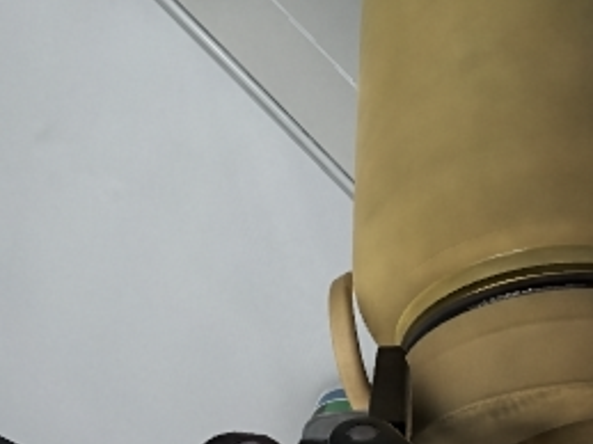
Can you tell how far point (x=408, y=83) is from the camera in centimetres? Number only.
16.7
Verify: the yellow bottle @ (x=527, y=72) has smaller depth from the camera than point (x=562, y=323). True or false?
false
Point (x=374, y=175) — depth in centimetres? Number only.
16.4
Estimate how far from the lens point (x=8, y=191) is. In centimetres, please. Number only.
48.5
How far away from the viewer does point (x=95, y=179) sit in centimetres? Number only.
46.1
